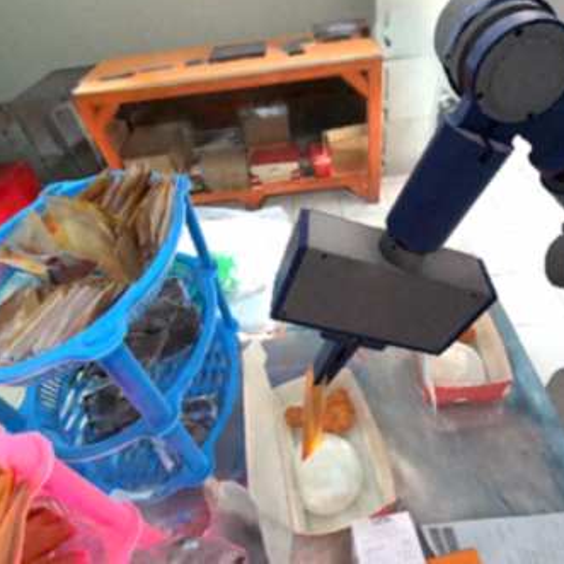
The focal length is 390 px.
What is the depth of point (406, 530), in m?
0.36
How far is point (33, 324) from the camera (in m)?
0.31
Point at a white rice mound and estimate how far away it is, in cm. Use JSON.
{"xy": [319, 471], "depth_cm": 47.5}
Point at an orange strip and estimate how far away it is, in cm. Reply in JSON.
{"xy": [314, 402], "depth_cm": 39.0}
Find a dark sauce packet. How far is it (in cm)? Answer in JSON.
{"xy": [184, 319], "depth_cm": 49.4}
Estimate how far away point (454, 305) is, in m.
0.29
